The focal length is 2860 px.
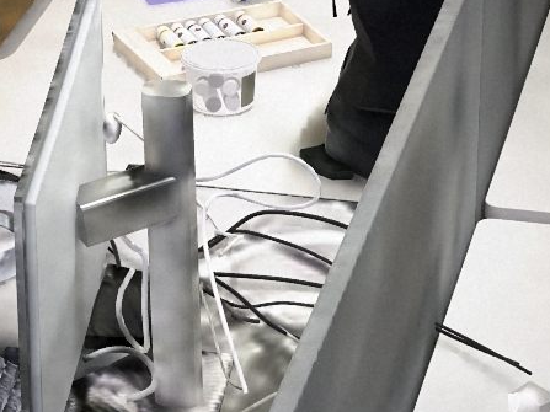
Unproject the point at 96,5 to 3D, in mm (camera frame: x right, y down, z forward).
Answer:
(-213, -240, 3422)

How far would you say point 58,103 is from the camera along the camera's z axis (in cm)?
315.7

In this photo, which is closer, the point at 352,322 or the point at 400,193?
the point at 352,322

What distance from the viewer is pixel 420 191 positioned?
3.34 m

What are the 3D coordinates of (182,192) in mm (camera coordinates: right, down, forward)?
(-106, -16, 3298)

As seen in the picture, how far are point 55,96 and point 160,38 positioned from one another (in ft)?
3.96

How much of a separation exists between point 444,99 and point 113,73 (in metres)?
0.94

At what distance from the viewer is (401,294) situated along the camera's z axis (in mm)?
3281

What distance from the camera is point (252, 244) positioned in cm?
381.5

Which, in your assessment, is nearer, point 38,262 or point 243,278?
point 38,262

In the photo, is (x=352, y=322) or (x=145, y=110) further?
(x=145, y=110)

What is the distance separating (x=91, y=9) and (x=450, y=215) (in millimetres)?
557

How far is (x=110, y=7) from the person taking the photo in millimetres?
4503

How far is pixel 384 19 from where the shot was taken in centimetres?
380.6

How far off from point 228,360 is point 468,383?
0.30 meters

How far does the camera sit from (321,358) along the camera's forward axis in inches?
110.27

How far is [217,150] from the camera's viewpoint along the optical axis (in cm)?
406.1
